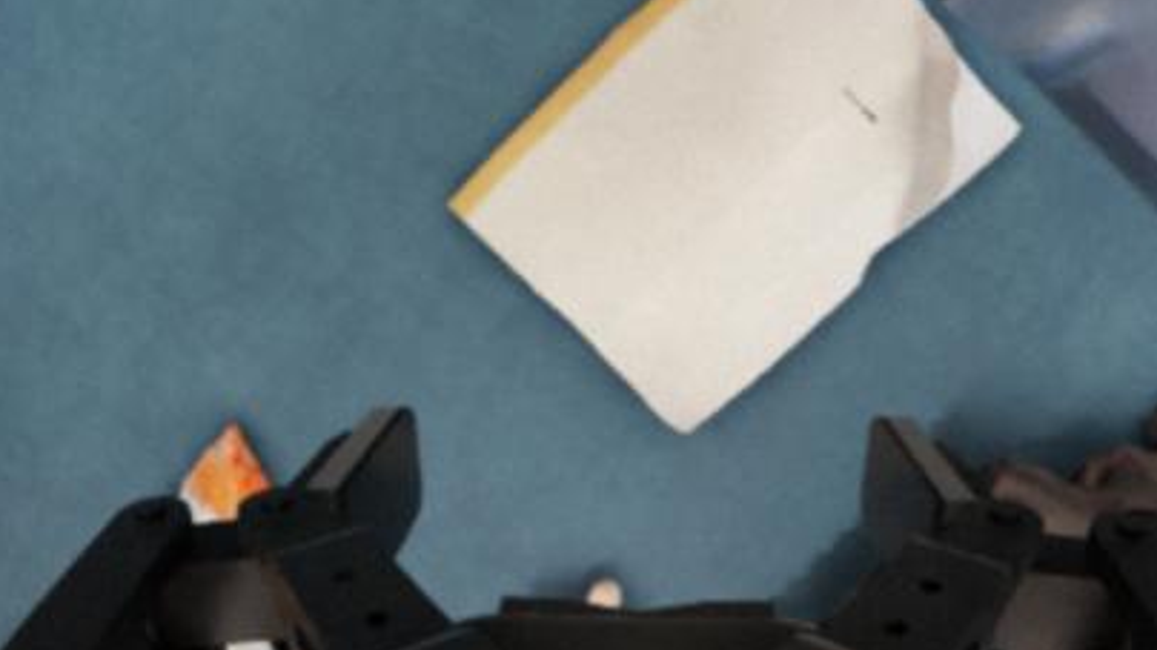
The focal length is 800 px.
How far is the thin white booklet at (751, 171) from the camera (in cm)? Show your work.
True span: about 14.8 cm
Edge pixels: (616, 28), (856, 282)
Span in pixels = sqrt((856 - 616)^2 + (282 - 28)^2) = 349 px
Distance = focal length * true span / span in pixels = 800 * 14.8 / 349 = 33.9 cm
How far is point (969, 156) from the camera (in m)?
0.323
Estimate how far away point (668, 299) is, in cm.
34.2
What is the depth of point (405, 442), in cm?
13.7
